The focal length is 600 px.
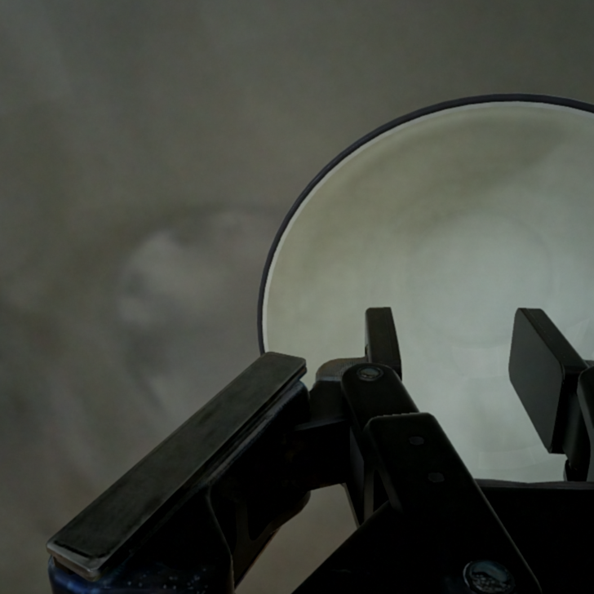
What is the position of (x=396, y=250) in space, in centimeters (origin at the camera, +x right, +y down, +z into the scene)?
(4.3, -2.0, 25.8)

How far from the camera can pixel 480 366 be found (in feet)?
0.87

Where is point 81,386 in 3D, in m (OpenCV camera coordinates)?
(-0.120, 0.050, 0.336)

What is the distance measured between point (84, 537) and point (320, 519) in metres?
0.27

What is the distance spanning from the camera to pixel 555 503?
89mm

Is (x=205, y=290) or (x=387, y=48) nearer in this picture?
(x=387, y=48)

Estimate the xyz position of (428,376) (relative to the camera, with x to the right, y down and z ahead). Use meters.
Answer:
(0.059, 0.035, 0.268)

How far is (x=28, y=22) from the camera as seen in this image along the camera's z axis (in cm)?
27.2

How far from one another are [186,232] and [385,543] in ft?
0.74

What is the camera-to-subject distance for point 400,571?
7.8 cm

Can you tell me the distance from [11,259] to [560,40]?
0.905 feet

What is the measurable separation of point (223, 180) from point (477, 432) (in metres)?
0.16

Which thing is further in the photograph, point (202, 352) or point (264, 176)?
point (202, 352)

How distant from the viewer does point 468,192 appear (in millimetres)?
242

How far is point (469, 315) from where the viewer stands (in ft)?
0.87

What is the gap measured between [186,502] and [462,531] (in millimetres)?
39

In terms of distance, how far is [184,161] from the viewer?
0.28m

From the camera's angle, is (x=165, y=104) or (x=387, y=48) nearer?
(x=387, y=48)

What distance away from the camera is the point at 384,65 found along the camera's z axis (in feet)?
0.80

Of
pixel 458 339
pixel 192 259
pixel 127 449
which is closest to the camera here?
pixel 458 339

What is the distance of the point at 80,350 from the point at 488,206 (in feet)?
0.73

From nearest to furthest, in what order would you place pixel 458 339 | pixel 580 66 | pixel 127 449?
1. pixel 580 66
2. pixel 458 339
3. pixel 127 449

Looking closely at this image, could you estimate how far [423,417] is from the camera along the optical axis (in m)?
0.10
